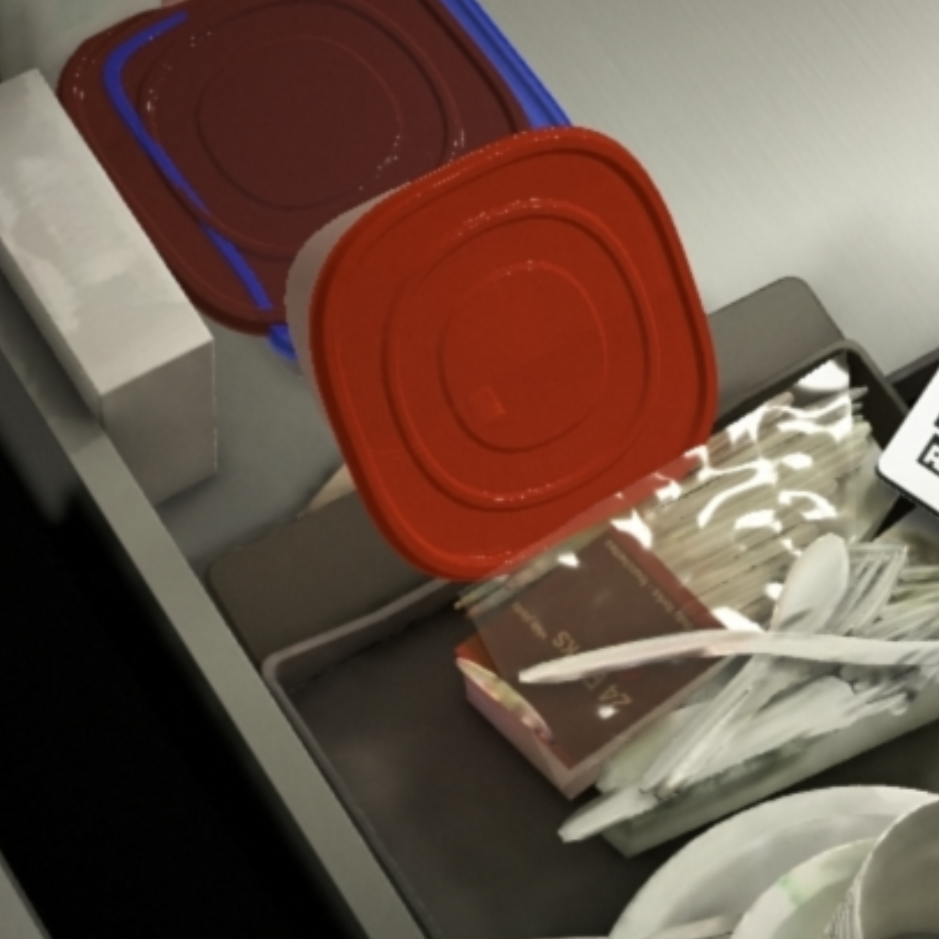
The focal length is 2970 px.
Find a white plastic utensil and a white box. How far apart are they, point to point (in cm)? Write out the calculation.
White plastic utensil: pixel (810, 718), depth ≈ 112.9 cm
White box: pixel (51, 257), depth ≈ 115.0 cm
Difference across the image ≈ 34.2 cm
Depth difference = 115.0 - 112.9 = 2.1 cm
Straight-line distance = sqrt(difference across the image^2 + depth difference^2) = sqrt(34.2^2 + 2.1^2) = 34.3 cm
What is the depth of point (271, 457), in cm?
125.9
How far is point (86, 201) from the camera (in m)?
1.163
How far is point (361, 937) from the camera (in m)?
1.084
